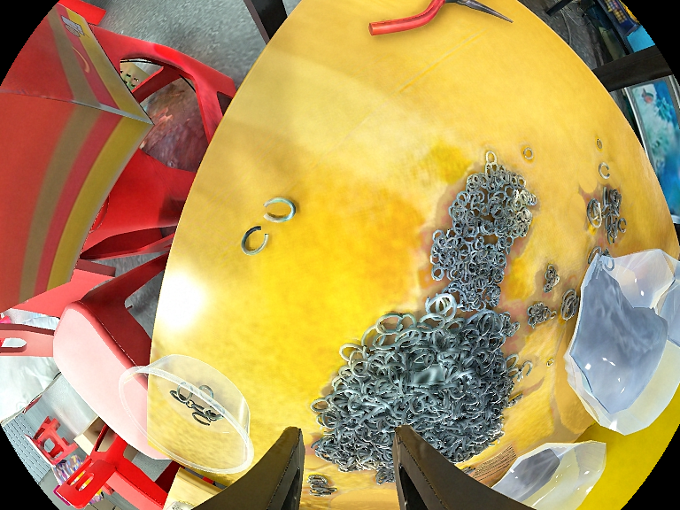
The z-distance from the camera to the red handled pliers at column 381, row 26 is 11.1cm.
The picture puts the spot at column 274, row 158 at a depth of 13.8cm.
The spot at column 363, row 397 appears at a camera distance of 15.6cm.
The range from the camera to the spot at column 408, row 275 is 15.4cm.
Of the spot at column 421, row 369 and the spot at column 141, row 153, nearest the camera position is the spot at column 421, row 369.
